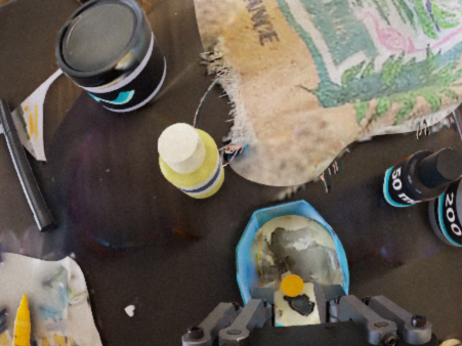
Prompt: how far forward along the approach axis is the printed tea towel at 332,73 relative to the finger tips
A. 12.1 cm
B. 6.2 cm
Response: B

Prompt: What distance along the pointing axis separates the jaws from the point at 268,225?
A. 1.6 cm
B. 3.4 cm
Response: B

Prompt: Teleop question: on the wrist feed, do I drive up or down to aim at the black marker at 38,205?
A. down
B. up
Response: B

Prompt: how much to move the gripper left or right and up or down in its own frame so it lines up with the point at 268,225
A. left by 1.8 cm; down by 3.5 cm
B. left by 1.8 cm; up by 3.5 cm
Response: B

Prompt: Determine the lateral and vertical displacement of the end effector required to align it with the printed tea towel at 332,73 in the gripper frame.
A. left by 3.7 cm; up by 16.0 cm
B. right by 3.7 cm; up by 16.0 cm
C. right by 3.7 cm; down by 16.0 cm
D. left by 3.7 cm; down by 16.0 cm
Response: B

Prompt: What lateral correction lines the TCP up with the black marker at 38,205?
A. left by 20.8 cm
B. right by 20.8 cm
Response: A

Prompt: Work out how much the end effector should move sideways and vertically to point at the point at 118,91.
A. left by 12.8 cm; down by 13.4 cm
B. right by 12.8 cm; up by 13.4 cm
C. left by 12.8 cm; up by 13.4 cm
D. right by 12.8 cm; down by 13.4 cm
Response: C

